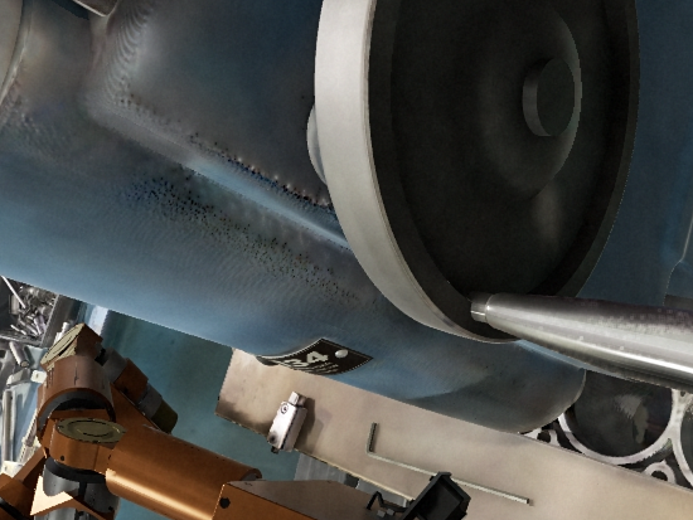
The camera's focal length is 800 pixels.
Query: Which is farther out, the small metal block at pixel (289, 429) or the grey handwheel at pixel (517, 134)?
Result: The small metal block.
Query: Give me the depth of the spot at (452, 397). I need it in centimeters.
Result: 39.3cm.
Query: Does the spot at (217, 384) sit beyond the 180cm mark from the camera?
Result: Nope.
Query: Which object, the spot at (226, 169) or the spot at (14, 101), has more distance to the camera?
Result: The spot at (226, 169).
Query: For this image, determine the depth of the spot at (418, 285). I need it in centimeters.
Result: 22.7cm.
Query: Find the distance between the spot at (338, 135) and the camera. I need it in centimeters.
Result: 21.0cm.
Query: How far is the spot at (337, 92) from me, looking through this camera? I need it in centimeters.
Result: 20.7cm.
